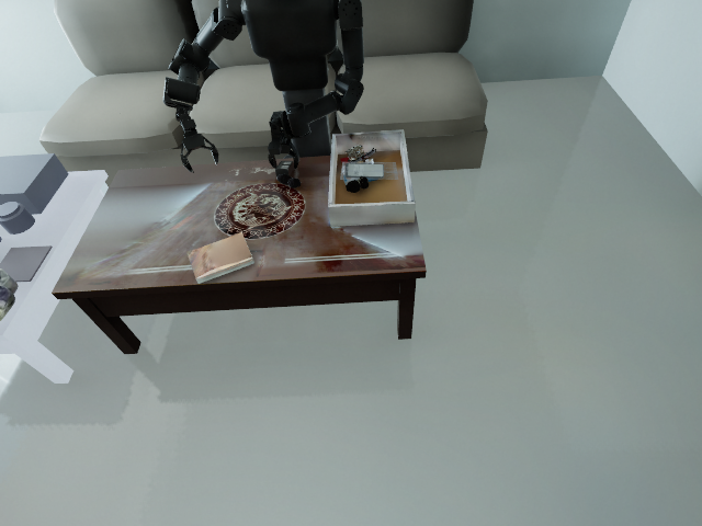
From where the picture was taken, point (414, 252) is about 1.59 m away.
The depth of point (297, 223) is 1.74 m.
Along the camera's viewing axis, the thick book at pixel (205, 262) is 1.57 m out.
